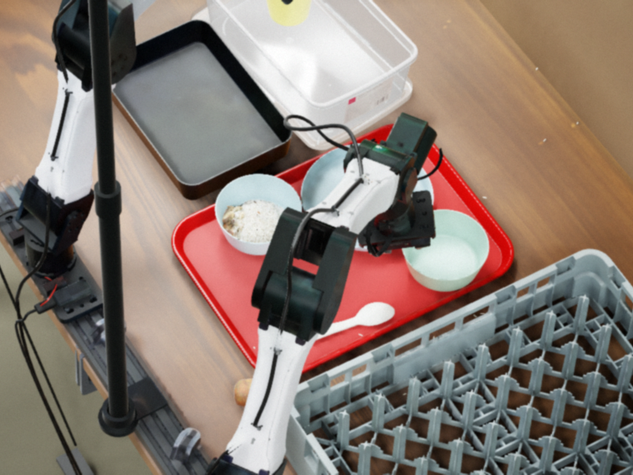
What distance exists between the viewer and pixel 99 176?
2534 mm

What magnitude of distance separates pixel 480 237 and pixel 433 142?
0.801 ft

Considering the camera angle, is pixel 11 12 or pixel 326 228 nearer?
pixel 326 228

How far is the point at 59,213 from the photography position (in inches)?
115.63

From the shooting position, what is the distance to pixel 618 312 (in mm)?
3027

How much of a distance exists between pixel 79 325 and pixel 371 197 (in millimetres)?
524

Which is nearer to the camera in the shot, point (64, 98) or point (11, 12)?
point (64, 98)

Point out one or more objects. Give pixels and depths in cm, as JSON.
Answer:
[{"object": "black tray", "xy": [191, 104], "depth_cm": 326.4}, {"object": "light blue bowl", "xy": [250, 191], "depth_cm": 314.6}, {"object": "gray dishwasher rack", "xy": [582, 270], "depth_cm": 302.4}, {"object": "white spoon", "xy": [386, 312], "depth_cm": 304.2}]

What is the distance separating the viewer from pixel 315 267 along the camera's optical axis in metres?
3.096

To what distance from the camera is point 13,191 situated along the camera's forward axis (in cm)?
314.6

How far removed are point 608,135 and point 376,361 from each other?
1.760ft

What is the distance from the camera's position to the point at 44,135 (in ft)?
10.596

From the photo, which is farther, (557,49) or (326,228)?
(557,49)

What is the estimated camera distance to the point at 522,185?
319.4cm

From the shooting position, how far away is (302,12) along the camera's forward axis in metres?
3.133

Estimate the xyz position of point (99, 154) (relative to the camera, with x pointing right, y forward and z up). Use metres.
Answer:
(-0.242, 2.503, 0.093)

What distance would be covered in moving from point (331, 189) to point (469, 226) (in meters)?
0.209

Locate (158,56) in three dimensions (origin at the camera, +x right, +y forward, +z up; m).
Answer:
(-0.232, 3.310, 0.266)
